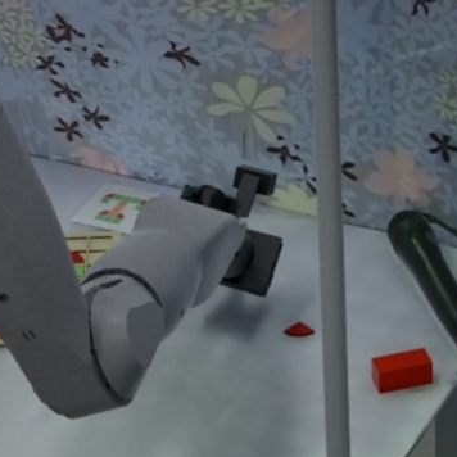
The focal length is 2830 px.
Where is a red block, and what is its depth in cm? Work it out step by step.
Pixel: (384, 367)
Edge pixels: (372, 376), (432, 364)
Span in the image = sqrt((432 - 372)^2 + (376 - 364)^2) = 61 px
Real span ≈ 6.7 cm
Distance from the camera = focal length * real span / span in the image = 2830 * 6.7 / 61 = 310.8 cm
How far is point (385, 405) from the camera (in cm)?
308.0
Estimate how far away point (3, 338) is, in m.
2.586
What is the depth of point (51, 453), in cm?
306.4
